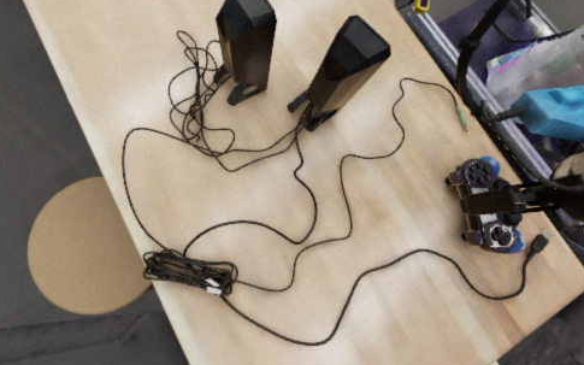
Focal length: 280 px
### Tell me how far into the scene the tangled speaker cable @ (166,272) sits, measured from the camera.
348 millimetres

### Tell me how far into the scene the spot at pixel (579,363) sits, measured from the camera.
1670 millimetres

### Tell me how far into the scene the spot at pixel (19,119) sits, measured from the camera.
1162 millimetres

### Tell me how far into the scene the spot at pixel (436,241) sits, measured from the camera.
492 millimetres

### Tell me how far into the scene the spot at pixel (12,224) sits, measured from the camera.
1073 millimetres

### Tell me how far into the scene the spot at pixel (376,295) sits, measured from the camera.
447 millimetres

